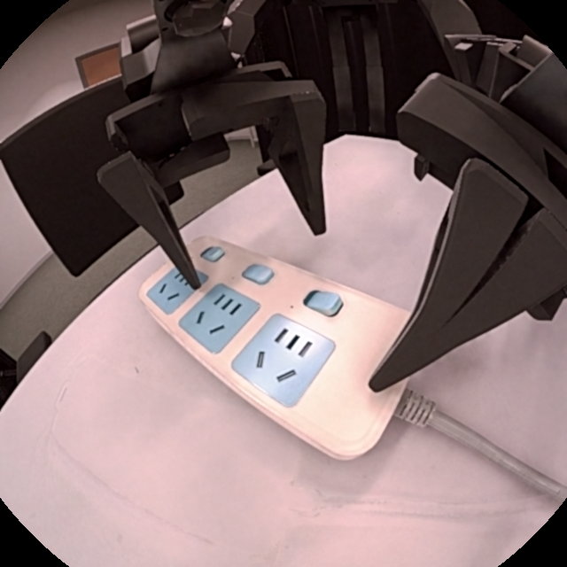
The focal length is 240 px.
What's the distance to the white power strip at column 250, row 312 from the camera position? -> About 0.117 metres.
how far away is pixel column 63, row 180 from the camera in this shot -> About 0.389 metres.
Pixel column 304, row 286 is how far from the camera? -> About 0.123 metres.
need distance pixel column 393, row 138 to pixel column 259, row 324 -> About 1.462 metres.
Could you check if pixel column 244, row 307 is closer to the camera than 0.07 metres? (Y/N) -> N.
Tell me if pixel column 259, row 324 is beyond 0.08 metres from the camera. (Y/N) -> Y.
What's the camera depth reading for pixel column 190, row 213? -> About 1.748 metres.
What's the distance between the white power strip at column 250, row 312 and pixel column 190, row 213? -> About 1.863 metres.
